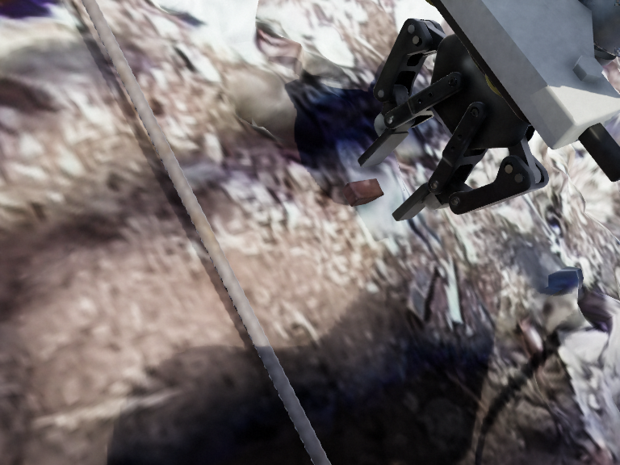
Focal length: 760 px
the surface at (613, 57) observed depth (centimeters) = 43.1
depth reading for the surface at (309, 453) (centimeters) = 39.4
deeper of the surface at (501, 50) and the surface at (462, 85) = surface at (462, 85)
